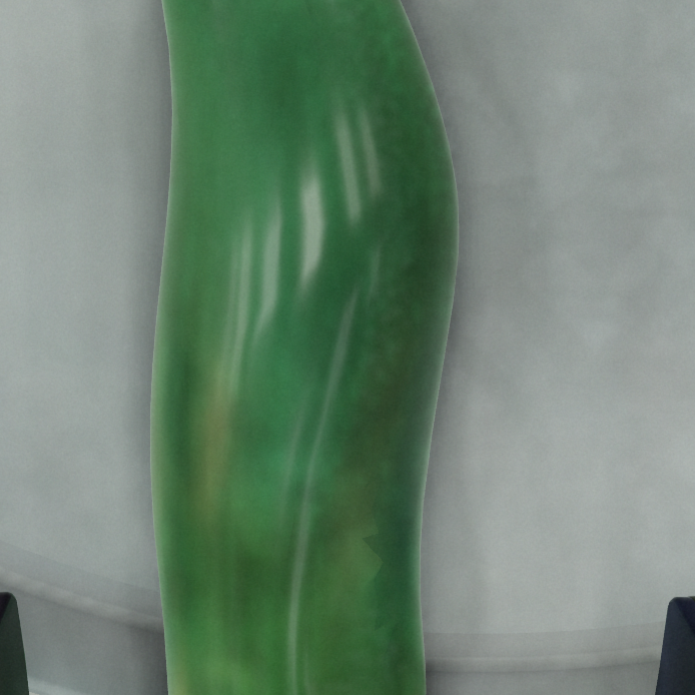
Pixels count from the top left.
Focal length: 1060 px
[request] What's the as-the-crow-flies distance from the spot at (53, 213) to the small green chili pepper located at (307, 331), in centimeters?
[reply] 4.0 centimeters.
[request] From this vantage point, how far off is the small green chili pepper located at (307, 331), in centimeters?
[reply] 9.4 centimeters.
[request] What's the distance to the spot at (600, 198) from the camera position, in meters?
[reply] 0.119 meters.
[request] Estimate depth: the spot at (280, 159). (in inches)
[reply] 3.5 inches.
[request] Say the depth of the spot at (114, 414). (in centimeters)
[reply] 12.8 centimeters.
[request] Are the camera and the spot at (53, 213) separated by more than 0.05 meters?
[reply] Yes.
